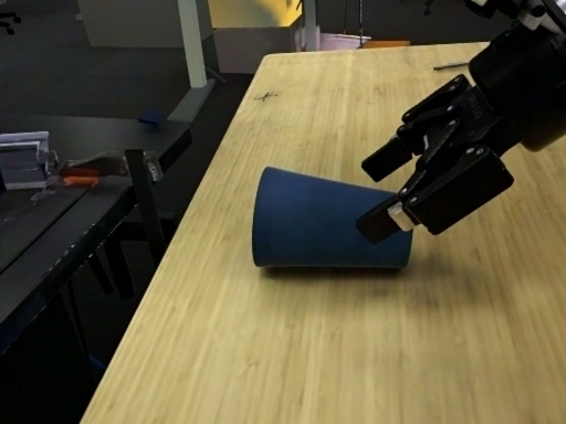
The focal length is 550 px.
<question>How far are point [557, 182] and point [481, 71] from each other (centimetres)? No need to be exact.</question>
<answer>approx. 25 cm</answer>
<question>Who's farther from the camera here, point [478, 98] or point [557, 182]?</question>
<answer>point [557, 182]</answer>
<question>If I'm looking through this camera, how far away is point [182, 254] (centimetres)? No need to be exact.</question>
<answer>approx. 50 cm</answer>
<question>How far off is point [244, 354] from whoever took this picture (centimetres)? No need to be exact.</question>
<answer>approx. 39 cm</answer>
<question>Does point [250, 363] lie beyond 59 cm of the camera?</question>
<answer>no</answer>
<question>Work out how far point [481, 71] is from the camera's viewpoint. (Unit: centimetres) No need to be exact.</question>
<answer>approx. 34 cm</answer>
